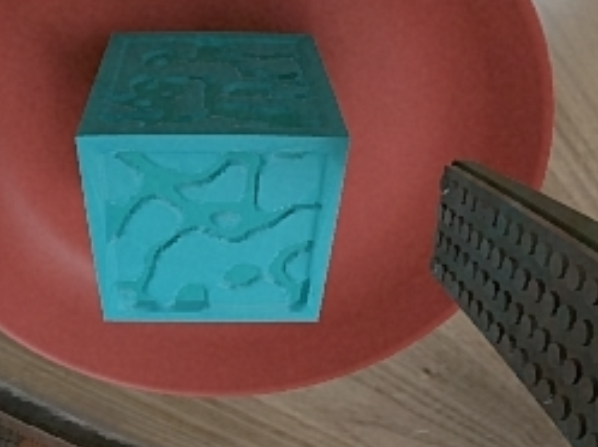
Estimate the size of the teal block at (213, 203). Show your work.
Actual size ~ 7.0 cm
Edges: (213, 31), (213, 321)
Size in pixels = 321 - 31 = 290 px
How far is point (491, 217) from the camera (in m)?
0.086
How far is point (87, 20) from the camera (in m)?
0.144
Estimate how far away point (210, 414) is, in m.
0.266
